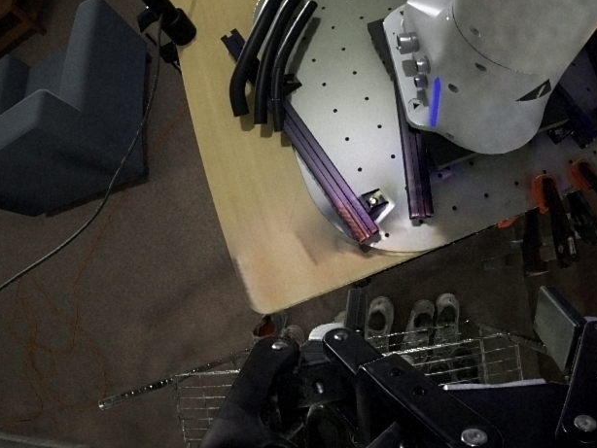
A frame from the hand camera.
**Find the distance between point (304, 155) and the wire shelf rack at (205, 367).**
0.95 meters

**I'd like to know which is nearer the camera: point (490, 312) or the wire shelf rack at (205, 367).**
Pretty sure it's the wire shelf rack at (205, 367).

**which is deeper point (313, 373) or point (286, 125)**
Looks like point (286, 125).

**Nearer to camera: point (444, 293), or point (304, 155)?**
Closer: point (304, 155)

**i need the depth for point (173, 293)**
Roughly 1.66 meters.

